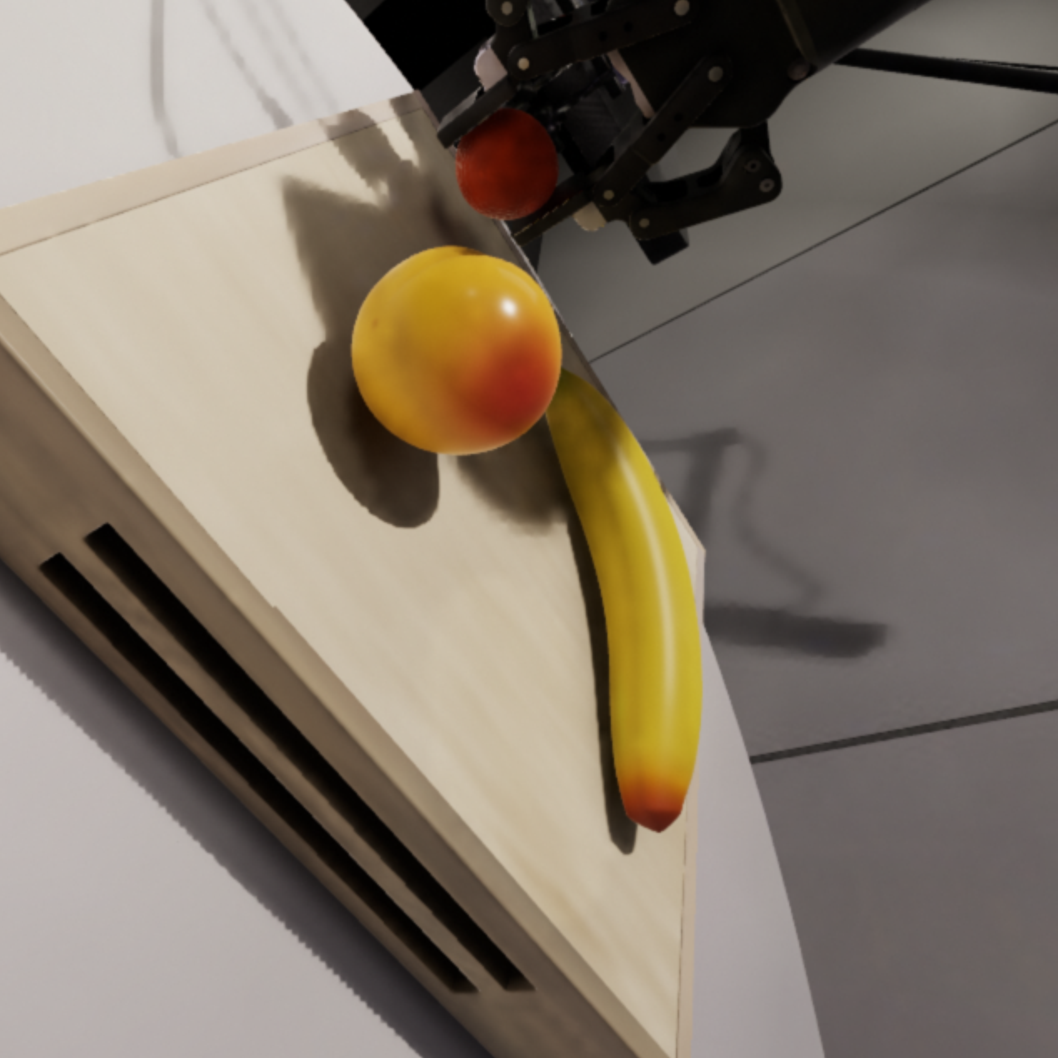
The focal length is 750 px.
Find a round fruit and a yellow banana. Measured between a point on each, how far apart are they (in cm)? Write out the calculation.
Round fruit: at (434, 356), depth ≈ 18.9 cm
Yellow banana: at (643, 698), depth ≈ 25.7 cm
Gap across the image ≈ 12.8 cm
Depth gap = 25.7 − 18.9 = 6.8 cm
Total distance = √(gap across the image² + depth gap²) = √(12.8² + 6.8²) = 14.5 cm
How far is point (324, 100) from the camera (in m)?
0.397
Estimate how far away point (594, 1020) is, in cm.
20.8
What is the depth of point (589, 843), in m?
0.234
